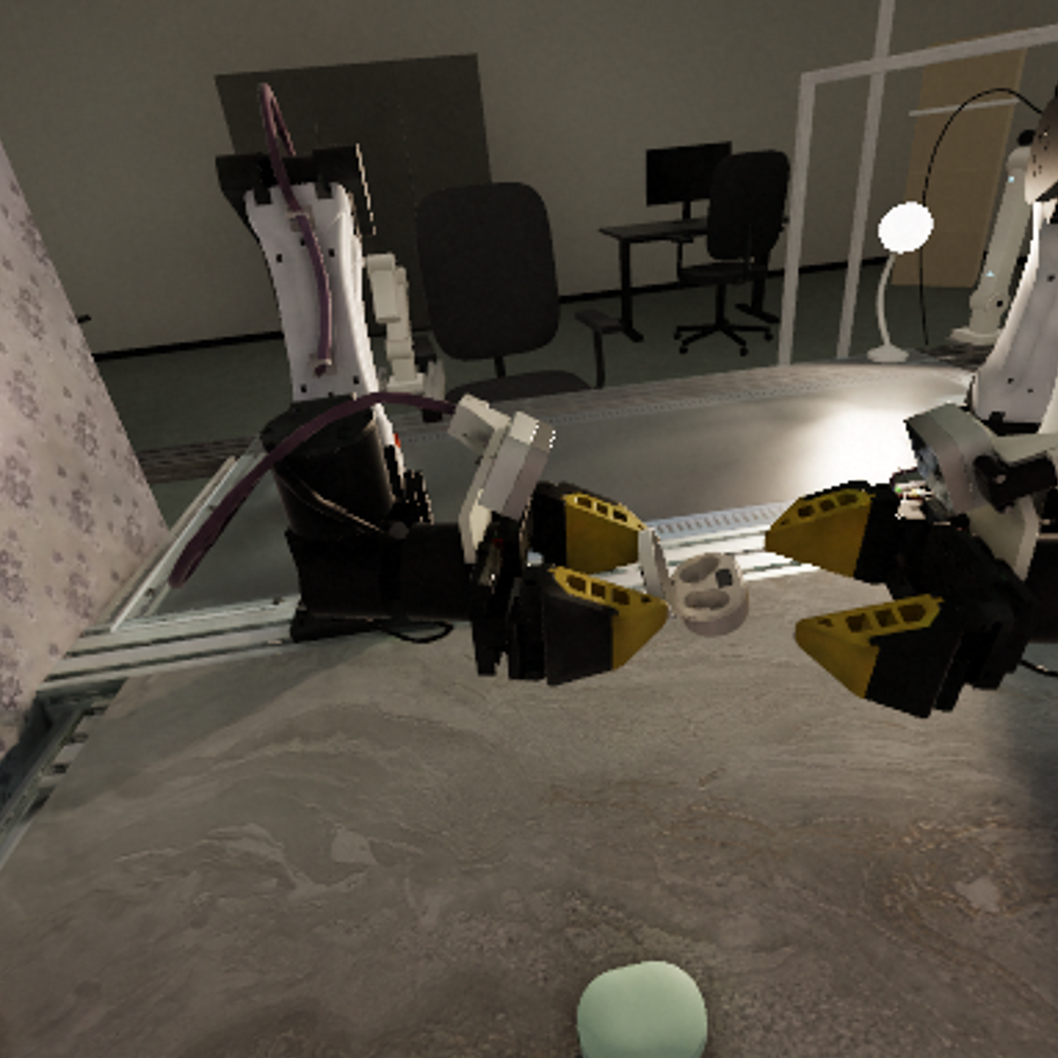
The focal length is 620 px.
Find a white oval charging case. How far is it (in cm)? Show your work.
Pixel: (725, 592)
Opposite edges: (641, 569), (748, 606)
Size in the image = sqrt((748 - 641)**2 + (606 - 569)**2) = 113 px
Real size ~ 5.9 cm
Distance from the camera = focal length * real size / size in the image = 620 * 5.9 / 113 = 32.4 cm
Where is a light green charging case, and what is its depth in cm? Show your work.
Pixel: (661, 1009)
Opposite edges: (577, 1043), (704, 1012)
Size in the image = sqrt((704 - 577)**2 + (1043 - 1012)**2) = 131 px
Real size ~ 5.9 cm
Distance from the camera = focal length * real size / size in the image = 620 * 5.9 / 131 = 27.9 cm
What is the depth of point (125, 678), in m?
0.556
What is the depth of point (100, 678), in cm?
55.7
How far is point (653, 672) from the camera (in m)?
0.501
